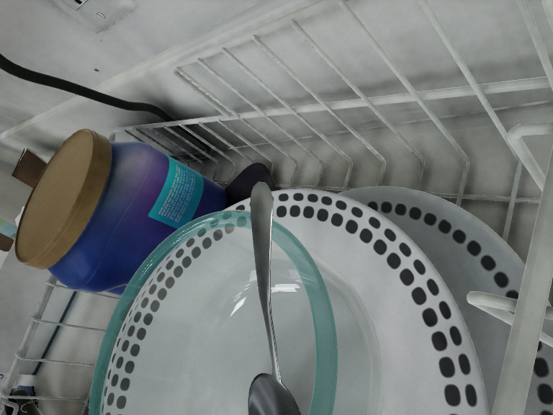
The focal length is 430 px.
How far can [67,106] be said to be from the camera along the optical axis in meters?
0.567

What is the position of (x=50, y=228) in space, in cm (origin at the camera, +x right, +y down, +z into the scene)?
(-21.0, 1.9, 40.1)

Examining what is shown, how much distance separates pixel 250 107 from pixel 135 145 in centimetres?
12.2

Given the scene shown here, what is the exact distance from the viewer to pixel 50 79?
346mm

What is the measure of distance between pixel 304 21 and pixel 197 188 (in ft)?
0.750

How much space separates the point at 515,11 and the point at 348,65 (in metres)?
0.114

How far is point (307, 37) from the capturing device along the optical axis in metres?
0.223

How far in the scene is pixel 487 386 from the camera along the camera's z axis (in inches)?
8.76

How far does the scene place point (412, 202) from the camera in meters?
0.278

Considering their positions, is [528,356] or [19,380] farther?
[19,380]

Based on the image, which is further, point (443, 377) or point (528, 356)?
point (443, 377)

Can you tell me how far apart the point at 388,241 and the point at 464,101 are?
15.2 centimetres

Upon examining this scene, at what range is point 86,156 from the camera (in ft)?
1.354

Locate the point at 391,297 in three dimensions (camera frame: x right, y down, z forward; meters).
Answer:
(0.060, 0.047, 0.221)

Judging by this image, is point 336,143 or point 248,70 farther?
point 336,143

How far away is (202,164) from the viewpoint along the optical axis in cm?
56.3

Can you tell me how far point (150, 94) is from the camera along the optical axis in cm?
45.4
